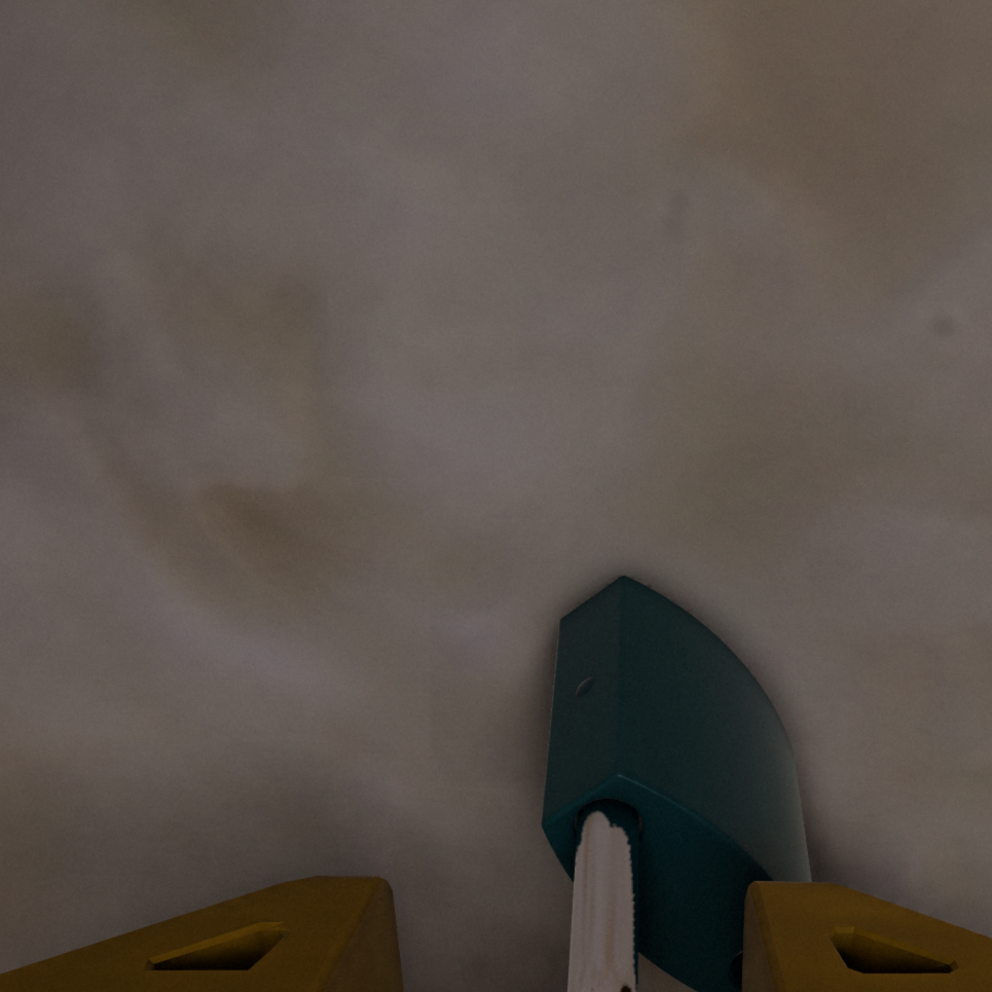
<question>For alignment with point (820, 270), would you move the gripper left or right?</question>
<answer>Right, I think.</answer>
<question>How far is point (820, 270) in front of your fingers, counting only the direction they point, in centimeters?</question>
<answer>About 3.6 centimeters.</answer>
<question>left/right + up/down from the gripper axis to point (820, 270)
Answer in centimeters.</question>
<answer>Shift 1.7 centimeters right and 2.8 centimeters up.</answer>
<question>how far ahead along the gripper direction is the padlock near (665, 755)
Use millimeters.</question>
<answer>Roughly 14 millimeters ahead of the tips.</answer>
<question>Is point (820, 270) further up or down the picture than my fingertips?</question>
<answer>In the picture, point (820, 270) appears further up.</answer>
